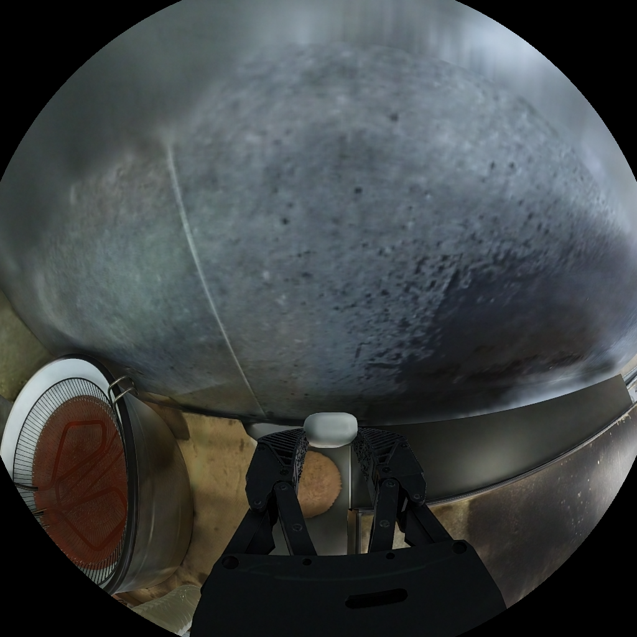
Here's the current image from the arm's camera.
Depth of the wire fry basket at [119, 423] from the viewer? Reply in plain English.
The wire fry basket at [119, 423] appears at a camera distance of 21.8cm.
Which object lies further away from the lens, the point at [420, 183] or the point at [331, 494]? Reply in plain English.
Depth comparison of the point at [420, 183] and the point at [331, 494]: the farther is the point at [331, 494].
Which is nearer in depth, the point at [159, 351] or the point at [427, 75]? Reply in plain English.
In the comparison between the point at [159, 351] and the point at [427, 75], the closer to the camera is the point at [427, 75].
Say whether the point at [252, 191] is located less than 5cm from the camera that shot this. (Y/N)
N
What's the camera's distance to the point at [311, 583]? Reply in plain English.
The range from the camera to the point at [311, 583] is 3.5cm.
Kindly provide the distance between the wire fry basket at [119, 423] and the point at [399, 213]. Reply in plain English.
The estimated distance from the point at [399, 213] to the wire fry basket at [119, 423] is 38.5cm.
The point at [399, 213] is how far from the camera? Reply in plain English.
The depth of the point at [399, 213] is 12.8cm.
